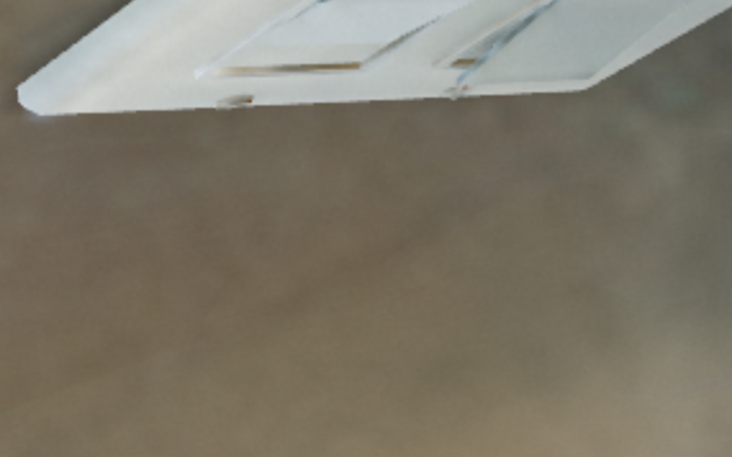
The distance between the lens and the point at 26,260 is 23.4 inches.
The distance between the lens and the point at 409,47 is 19.2 inches.
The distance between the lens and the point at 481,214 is 25.6 inches.
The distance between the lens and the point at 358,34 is 18.6 inches.
